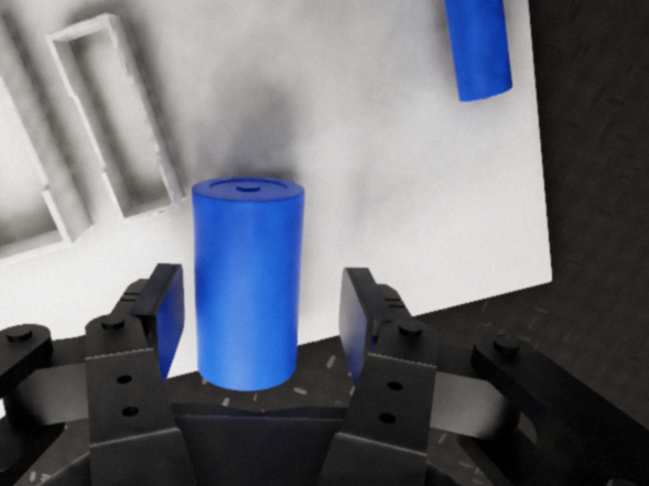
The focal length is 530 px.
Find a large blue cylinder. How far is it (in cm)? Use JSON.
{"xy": [266, 220], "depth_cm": 13.8}
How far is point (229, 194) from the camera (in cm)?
14.4
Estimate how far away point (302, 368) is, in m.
0.201
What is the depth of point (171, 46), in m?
0.152
